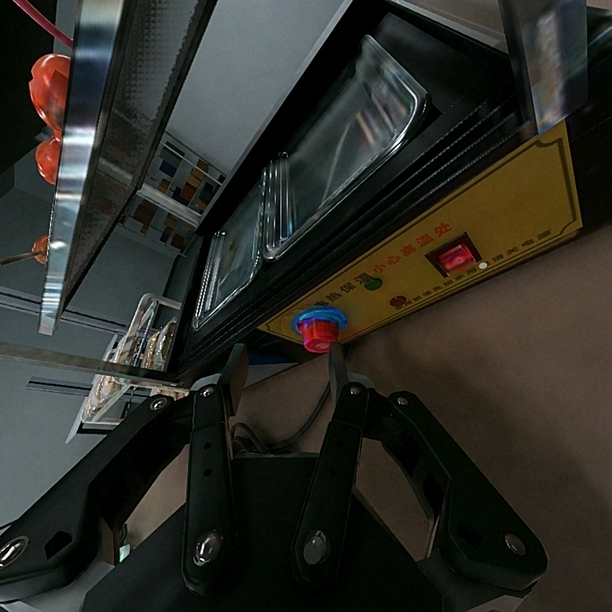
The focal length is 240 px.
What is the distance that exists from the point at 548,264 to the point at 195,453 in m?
0.250

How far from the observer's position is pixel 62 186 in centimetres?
14.2

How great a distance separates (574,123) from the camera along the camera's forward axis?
10.6cm

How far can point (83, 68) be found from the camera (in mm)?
103

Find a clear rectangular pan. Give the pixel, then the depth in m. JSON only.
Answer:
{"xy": [385, 105], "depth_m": 0.214}

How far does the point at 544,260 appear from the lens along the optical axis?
0.183 meters

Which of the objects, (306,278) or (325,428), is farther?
(325,428)

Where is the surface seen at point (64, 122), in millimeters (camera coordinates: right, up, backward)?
(-116, 88, -117)

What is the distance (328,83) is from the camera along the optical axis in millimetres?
322

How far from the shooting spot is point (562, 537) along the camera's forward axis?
133mm

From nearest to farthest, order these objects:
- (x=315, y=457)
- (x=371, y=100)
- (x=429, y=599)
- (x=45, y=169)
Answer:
(x=429, y=599)
(x=315, y=457)
(x=45, y=169)
(x=371, y=100)

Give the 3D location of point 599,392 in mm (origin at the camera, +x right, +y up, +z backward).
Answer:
(171, -50, -142)

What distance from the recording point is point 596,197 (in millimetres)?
137

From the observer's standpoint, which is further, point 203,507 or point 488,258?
point 488,258

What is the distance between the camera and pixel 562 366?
6.15 inches

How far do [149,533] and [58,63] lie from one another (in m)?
0.721

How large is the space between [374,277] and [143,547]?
0.173 metres

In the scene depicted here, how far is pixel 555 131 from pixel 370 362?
210 mm
